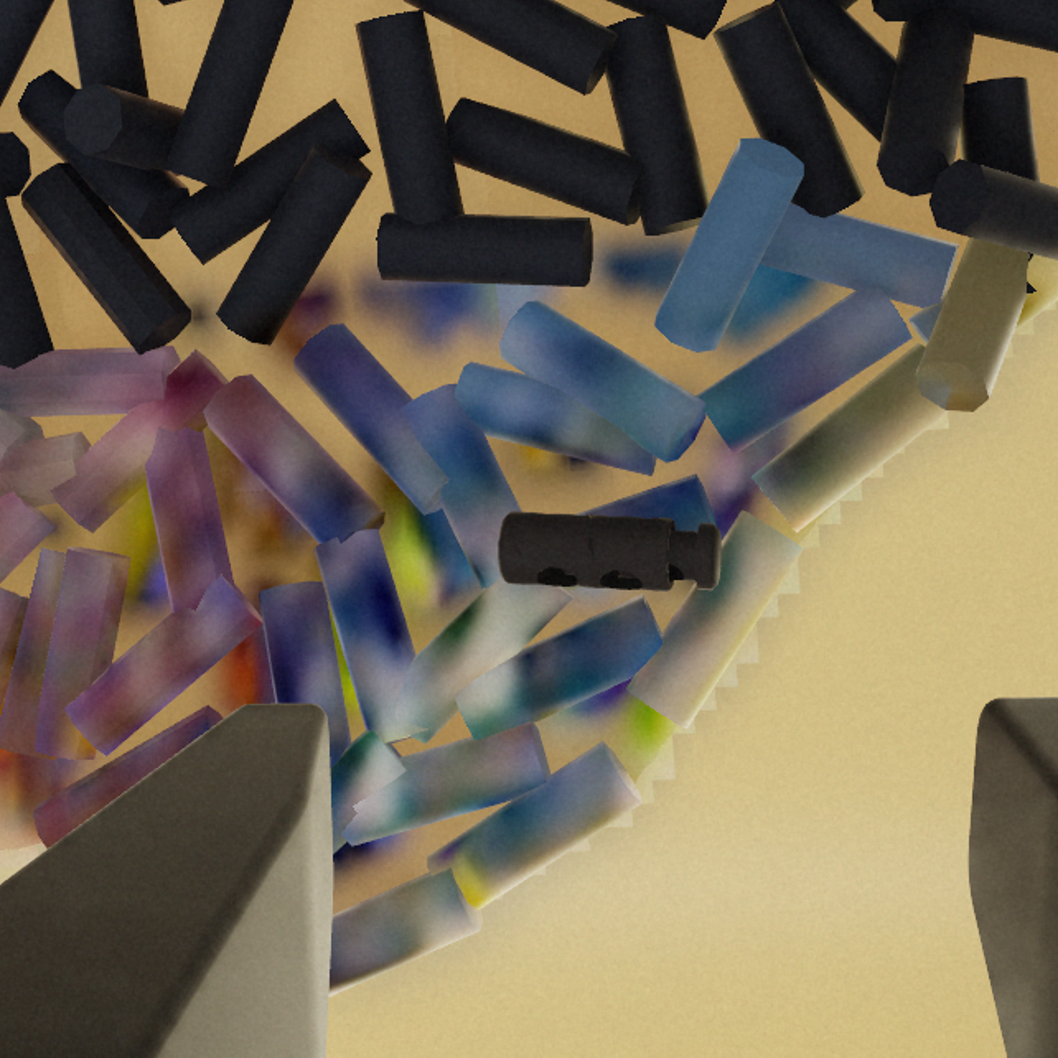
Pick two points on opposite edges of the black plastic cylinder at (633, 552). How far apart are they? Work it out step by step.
True size ≈ 2.4 cm
Opposite edges: (497, 546), (721, 557)
Size in pixels = sqrt((721 - 497)^2 + (557 - 546)^2) = 224 px
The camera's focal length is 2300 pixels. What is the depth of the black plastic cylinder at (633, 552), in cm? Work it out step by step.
Depth = focal length * true size / size in pixels = 2300 * 2.4 / 224 = 24.6 cm
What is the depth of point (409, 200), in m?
0.260
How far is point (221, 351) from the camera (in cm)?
27.3
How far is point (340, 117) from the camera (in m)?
0.263
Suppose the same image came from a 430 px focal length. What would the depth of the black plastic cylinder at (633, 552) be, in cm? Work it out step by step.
Depth = focal length * true size / size in pixels = 430 * 2.4 / 224 = 4.6 cm
